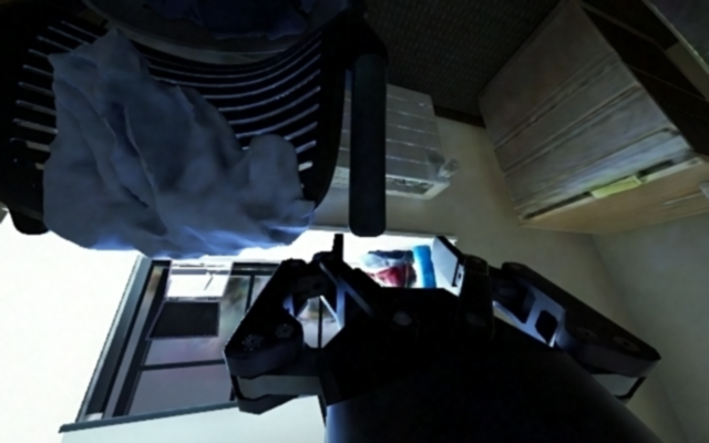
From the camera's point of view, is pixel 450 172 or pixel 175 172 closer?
pixel 175 172

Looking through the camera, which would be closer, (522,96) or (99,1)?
(99,1)

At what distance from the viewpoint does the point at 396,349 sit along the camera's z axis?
0.220 feet

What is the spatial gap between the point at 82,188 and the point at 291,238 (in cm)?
26.1

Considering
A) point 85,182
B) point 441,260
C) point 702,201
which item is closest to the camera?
point 441,260

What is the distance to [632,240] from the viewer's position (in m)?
0.929

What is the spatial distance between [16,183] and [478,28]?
126.5 centimetres

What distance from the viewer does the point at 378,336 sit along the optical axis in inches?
2.84

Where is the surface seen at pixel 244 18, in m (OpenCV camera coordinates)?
(-0.190, -0.351, 0.356)

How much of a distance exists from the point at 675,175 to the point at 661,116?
141 millimetres

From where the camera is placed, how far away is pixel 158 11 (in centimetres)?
39.8

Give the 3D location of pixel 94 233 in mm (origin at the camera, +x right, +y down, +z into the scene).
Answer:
(-324, 14, 257)

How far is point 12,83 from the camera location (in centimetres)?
26.8

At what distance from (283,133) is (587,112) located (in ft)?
2.864

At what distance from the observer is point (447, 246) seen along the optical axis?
0.143 m

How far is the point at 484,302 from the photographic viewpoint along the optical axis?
0.080m

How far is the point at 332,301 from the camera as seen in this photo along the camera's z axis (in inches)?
4.56
